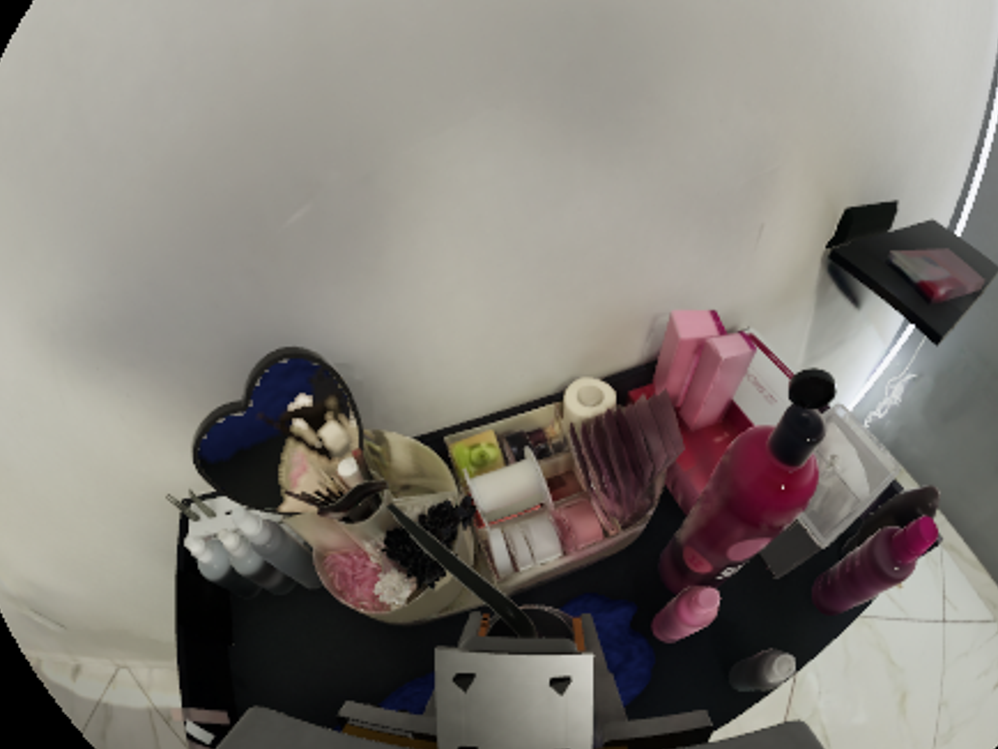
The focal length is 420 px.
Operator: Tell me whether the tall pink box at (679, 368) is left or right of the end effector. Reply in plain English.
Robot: Easy: right.
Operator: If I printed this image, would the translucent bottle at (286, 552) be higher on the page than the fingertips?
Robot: Yes.
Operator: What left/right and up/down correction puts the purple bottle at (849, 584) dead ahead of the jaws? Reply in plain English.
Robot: You'd go 26.8 centimeters right and 9.9 centimeters down.
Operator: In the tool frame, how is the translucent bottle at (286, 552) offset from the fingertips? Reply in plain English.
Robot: The fingertips will meet the translucent bottle at (286, 552) after a gripper-frame move of 21.2 centimeters left, 6.6 centimeters down and 14.4 centimeters forward.
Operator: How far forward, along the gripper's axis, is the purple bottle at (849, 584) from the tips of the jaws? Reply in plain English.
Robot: Something like 12.0 centimeters.
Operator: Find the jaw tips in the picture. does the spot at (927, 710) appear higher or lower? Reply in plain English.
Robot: In the picture, the spot at (927, 710) appears lower than the jaw tips.
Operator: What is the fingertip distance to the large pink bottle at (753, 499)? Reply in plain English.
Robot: About 14.1 centimeters from the large pink bottle at (753, 499).
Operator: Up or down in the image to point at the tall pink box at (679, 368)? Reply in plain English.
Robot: The gripper should go up.
